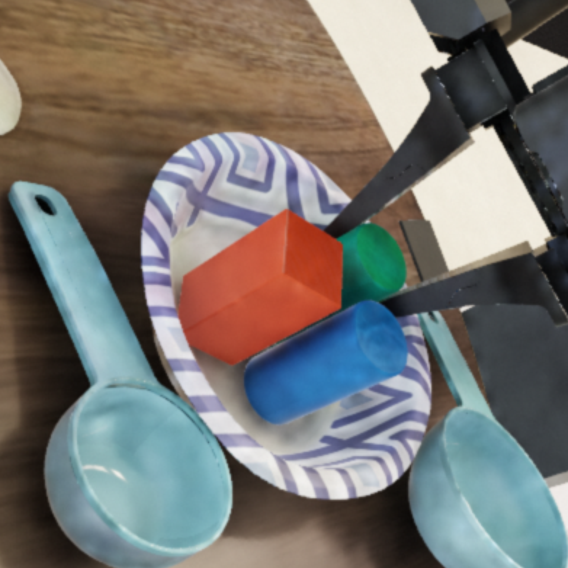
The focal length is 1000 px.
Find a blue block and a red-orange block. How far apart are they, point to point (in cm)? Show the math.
Blue block: at (286, 397), depth: about 37.7 cm
Red-orange block: at (244, 279), depth: about 35.2 cm
Offset across the image: about 4.6 cm
Depth offset = 37.7 - 35.2 = 2.5 cm
Distance = sqrt(offset across the image^2 + depth offset^2) = sqrt(4.6^2 + 2.5^2) = 5.2 cm
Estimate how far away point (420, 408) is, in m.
0.404
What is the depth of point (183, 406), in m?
0.329
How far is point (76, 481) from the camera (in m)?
0.286
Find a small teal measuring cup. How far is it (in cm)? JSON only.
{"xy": [128, 501], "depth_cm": 33.3}
